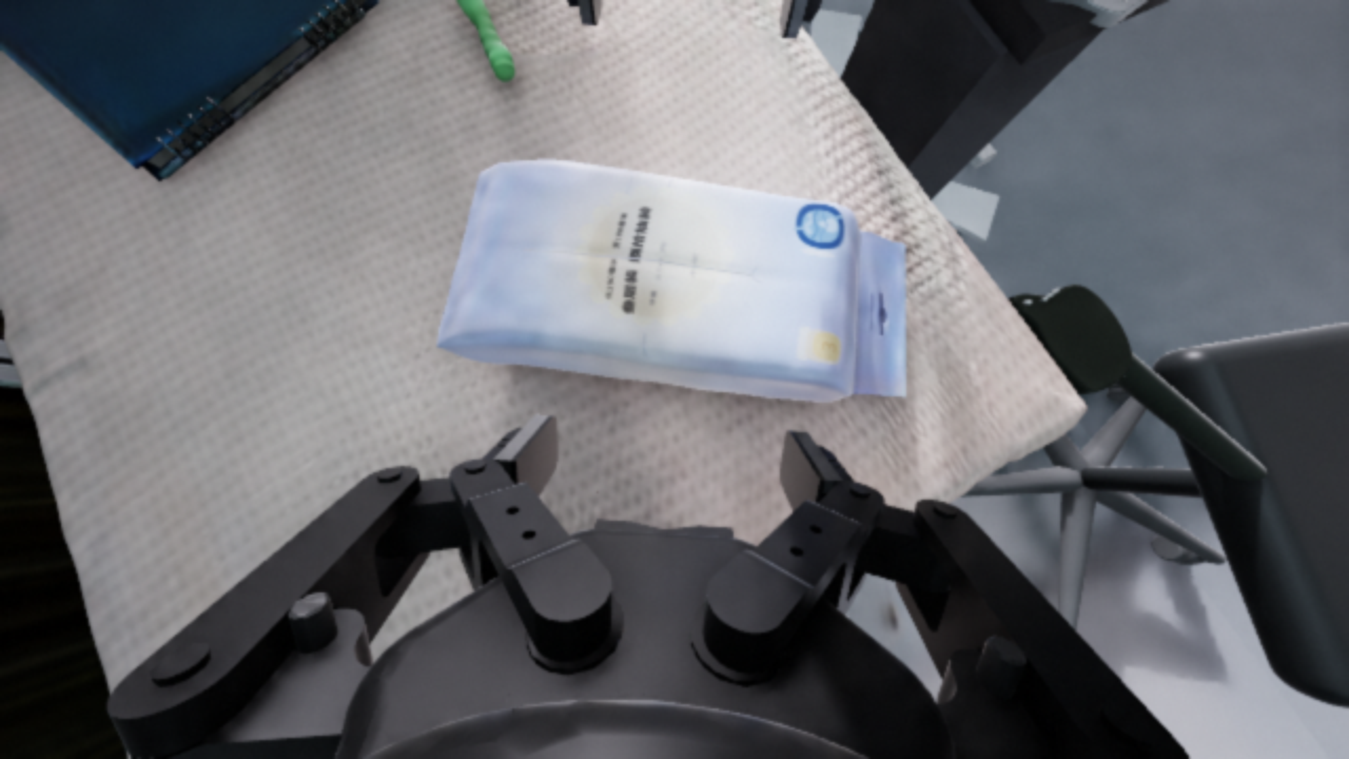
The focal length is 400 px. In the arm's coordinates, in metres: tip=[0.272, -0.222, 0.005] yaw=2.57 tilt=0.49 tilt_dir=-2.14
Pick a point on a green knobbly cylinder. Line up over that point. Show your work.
Green knobbly cylinder: at (506, 70)
Going straight down, the gripper lands at: (670, 447)
Offset right in the picture ≈ -0.139 m
Offset up in the picture ≈ 0.264 m
Picture right, in the arm's axes = (cos(yaw), sin(yaw)) = (cos(2.57), sin(2.57)) = (-0.841, 0.541)
Picture up, in the arm's axes = (-sin(yaw), cos(yaw)) = (-0.541, -0.841)
Move = offset right × picture right + offset up × picture up = -0.139 × (-0.841, 0.541) + 0.264 × (-0.541, -0.841) = (-0.026, -0.297) m
Goal = tip + move = (0.272, -0.222) + (-0.026, -0.297) = (0.246, -0.519) m
Length of the move = √((-0.026)² + (-0.297)²) = 0.298 m
Lined up to begin with (within 0.02 m)? 0.298 ≥ 0.02, so no
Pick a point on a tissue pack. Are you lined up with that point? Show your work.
Tissue pack: at (549, 262)
Going straight down, the gripper lands at: (670, 447)
Offset right in the picture ≈ -0.068 m
Offset up in the picture ≈ 0.088 m
Picture right, in the arm's axes = (cos(yaw), sin(yaw)) = (cos(2.57), sin(2.57)) = (-0.841, 0.541)
Picture up, in the arm's axes = (-sin(yaw), cos(yaw)) = (-0.541, -0.841)
Move = offset right × picture right + offset up × picture up = -0.068 × (-0.841, 0.541) + 0.088 × (-0.541, -0.841) = (0.010, -0.111) m
Goal = tip + move = (0.272, -0.222) + (0.010, -0.111) = (0.282, -0.333) m
Length of the move = √(0.010² + (-0.111)²) = 0.111 m
Lined up (within 0.02 m)? 0.111 ≥ 0.02, so no
